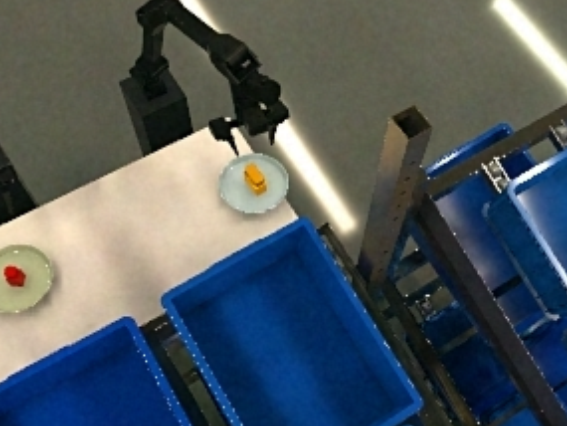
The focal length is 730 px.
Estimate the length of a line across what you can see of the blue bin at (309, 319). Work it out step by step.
Actual size ≈ 35.8 cm
Edge pixels: (216, 401), (368, 312)
Apparent size = √((368 - 216)² + (401 - 312)²) = 176 px
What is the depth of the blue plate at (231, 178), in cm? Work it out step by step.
Actual size ≈ 18.2 cm
Edge pixels: (219, 183), (287, 183)
Apparent size = 287 - 219 = 68 px
Distance from the camera = focal length · actual size / apparent size = 730 · 18.2 / 68 = 195.4 cm
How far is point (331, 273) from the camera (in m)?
1.564
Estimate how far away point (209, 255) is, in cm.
184.8
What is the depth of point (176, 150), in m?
1.972
